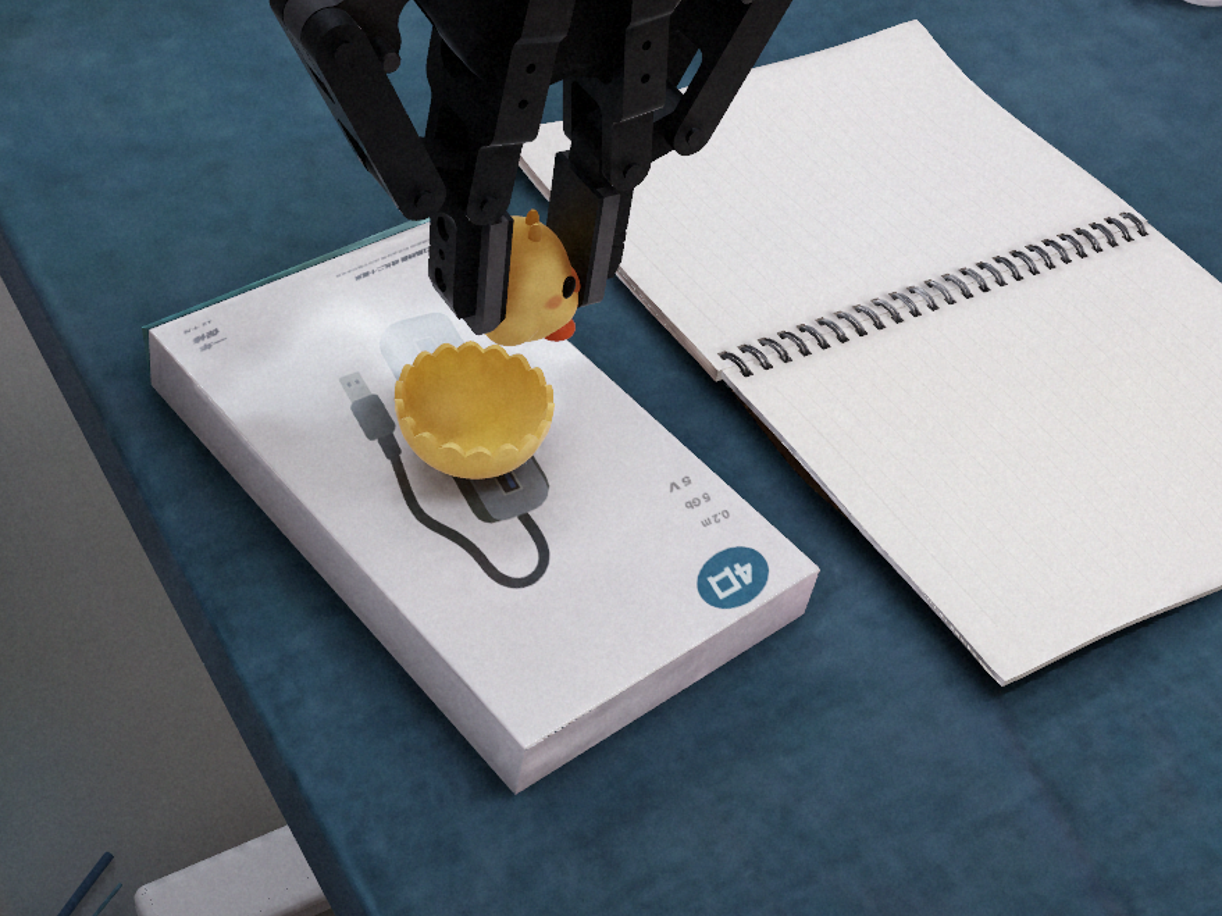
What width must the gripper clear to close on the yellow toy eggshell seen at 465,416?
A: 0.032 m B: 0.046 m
B
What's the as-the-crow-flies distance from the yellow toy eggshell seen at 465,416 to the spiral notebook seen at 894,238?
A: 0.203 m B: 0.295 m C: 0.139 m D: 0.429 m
A
